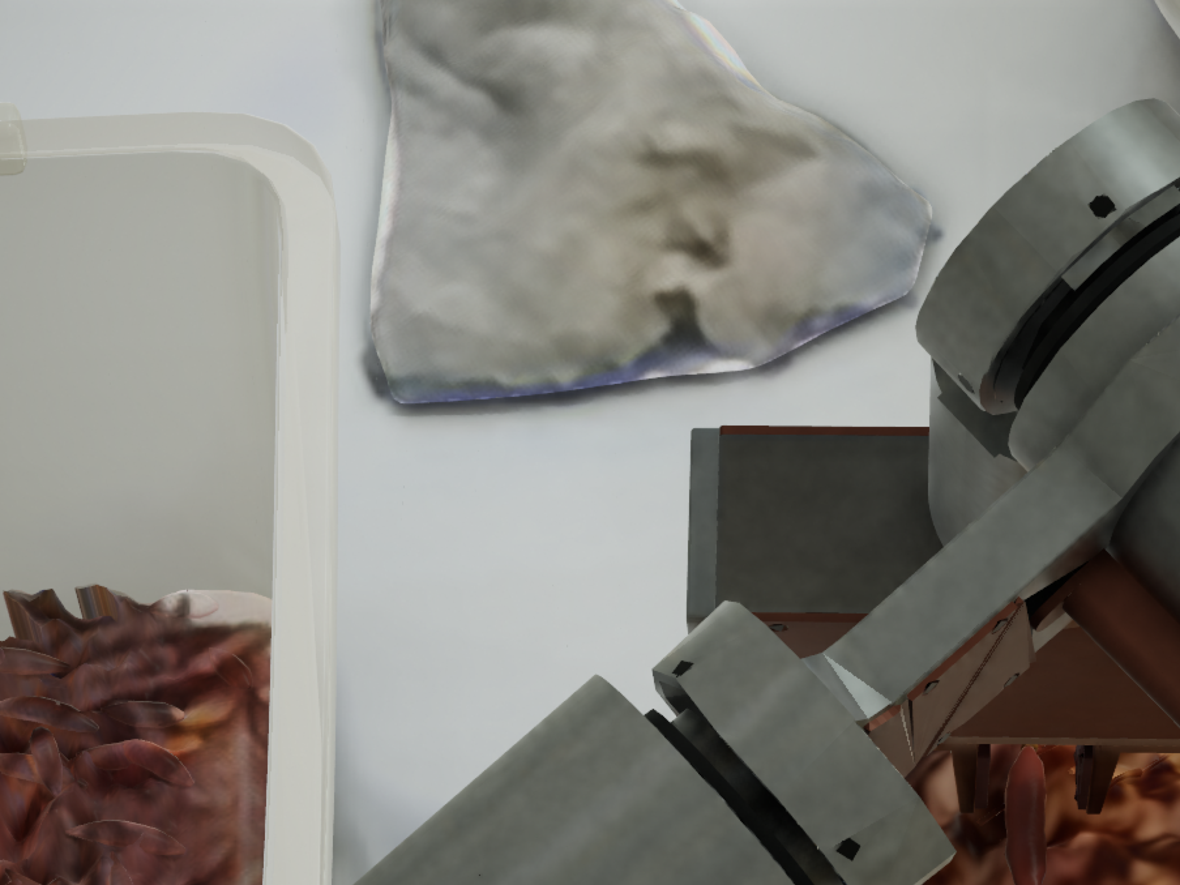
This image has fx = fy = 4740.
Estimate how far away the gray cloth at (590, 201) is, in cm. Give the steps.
Physical span ≈ 15.6 cm
Edges: (381, 201), (928, 201)
Apparent span = 928 - 381 = 547 px
Depth = focal length * physical span / apparent span = 4740 * 15.6 / 547 = 135.2 cm
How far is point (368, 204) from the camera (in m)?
1.36
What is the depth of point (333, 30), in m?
1.40
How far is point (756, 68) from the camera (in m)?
1.39
